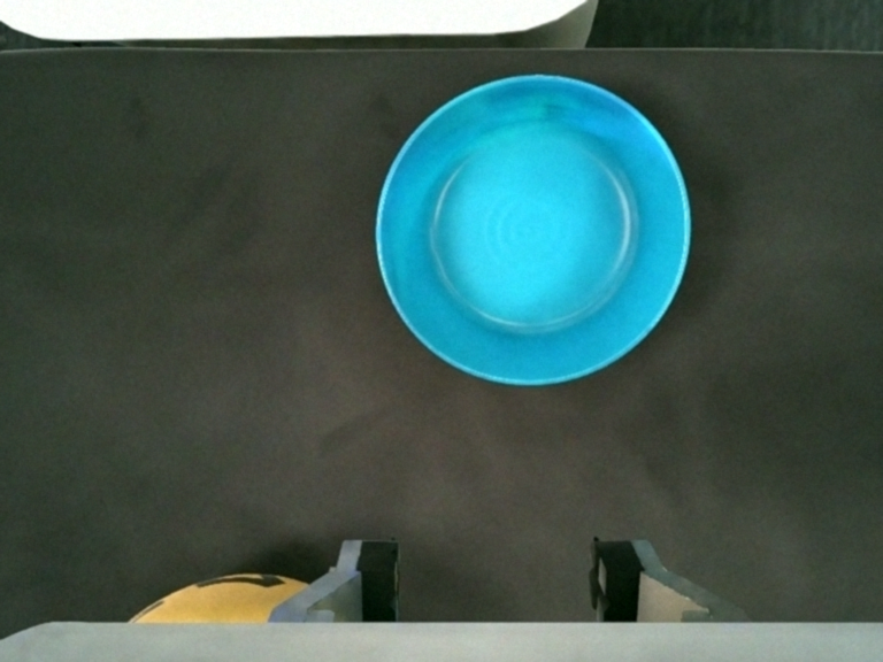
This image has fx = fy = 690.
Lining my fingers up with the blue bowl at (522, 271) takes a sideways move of 0.022m right.
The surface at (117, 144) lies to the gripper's left.
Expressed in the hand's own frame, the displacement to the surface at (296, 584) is 0.082m left, 0.085m down and 0.123m forward.
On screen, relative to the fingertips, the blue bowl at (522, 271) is higher.
